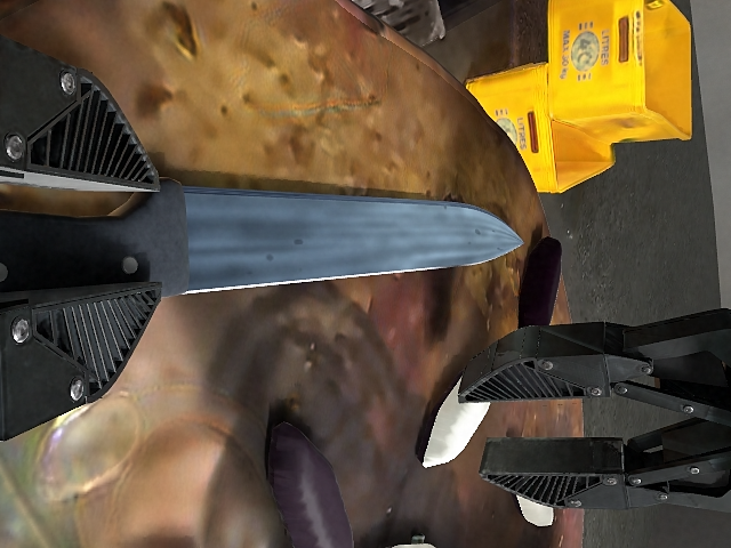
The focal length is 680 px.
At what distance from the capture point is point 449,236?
35.1 centimetres

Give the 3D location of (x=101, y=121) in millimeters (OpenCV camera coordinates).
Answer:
(-62, -36, 160)

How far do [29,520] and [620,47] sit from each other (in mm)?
1816

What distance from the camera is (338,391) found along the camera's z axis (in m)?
0.289

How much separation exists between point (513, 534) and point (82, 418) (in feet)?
1.059

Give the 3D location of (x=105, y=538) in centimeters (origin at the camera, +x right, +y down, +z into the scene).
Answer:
(-7.7, 7.9, 20.3)

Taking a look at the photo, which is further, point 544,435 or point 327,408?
point 544,435

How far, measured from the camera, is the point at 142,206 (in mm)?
196

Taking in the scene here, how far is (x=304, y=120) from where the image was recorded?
267 mm

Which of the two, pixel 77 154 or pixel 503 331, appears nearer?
pixel 77 154

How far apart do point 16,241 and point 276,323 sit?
11.0 centimetres

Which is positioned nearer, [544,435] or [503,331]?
[503,331]

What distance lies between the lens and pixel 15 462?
18.1 centimetres

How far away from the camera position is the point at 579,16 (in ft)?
5.853

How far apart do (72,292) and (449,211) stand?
0.739 feet

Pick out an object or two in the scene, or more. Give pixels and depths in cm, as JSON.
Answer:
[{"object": "large steel knife", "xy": [318, 239], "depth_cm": 26.6}, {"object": "yellow crate", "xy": [593, 93], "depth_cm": 176.0}]

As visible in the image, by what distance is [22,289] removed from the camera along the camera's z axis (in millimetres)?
166

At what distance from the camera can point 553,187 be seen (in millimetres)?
1907
